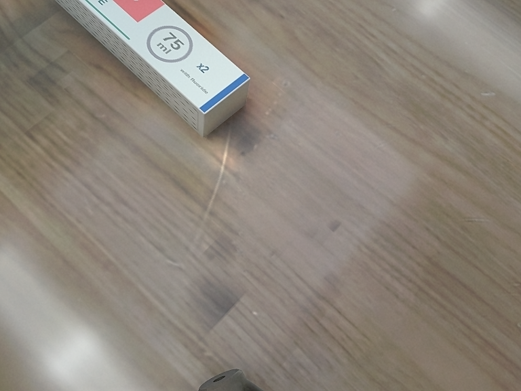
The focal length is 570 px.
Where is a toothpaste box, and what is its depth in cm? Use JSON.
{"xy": [172, 77], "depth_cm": 31.5}
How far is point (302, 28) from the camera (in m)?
0.371
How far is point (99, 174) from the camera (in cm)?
32.1
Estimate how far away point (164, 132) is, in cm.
33.4
